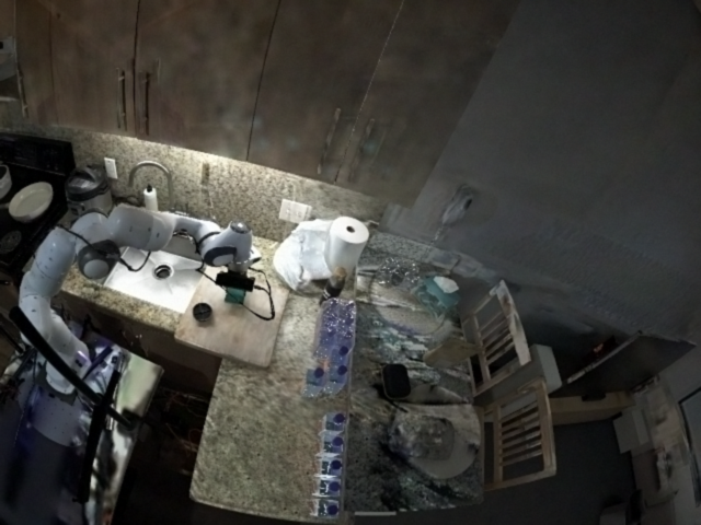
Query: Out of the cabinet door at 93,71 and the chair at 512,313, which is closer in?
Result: cabinet door
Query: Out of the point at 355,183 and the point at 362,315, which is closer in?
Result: point at 355,183
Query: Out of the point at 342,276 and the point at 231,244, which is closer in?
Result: point at 231,244
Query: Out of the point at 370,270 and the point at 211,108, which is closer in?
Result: point at 211,108
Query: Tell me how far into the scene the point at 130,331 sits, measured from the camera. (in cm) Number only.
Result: 114.2
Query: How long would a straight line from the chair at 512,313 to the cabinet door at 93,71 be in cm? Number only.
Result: 203.5
